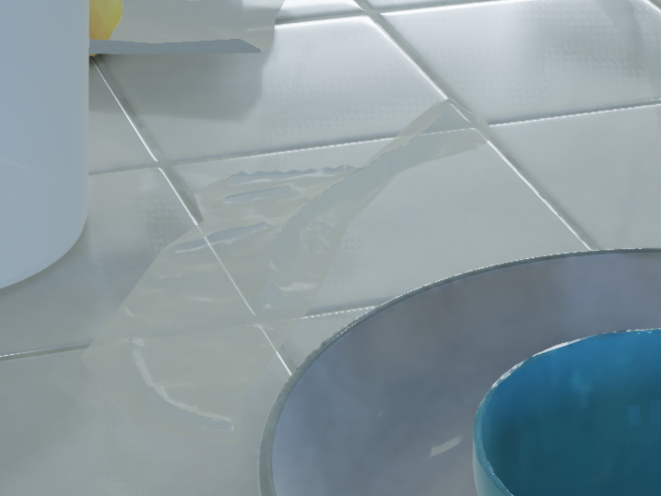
1. From the camera's point of view, how much farther is point [376, 53] than point [277, 403]?
A. 134 mm
B. 291 mm
B
2. I want to know how far the clear plastic wrapper at pixel [156, 371] is from the camera.
A. 632 mm
B. 397 mm
C. 157 mm
D. 249 mm
A
3. How far does the camera sit from point [654, 407]?
A. 300 mm
B. 546 mm
B
4. Say the depth of point [606, 43].
A. 858 mm
B. 1496 mm
C. 2608 mm
A
5. Checking: how far is point [456, 464] from my camera right now?
A. 580 mm
B. 376 mm
A
6. For this image, determine the depth of point [495, 88].
A. 818 mm
B. 201 mm
C. 406 mm
D. 1650 mm
A
7. Please tell me the depth of point [635, 206] as seen from the camera.
A. 1450 mm
B. 2039 mm
C. 734 mm
D. 1031 mm
C
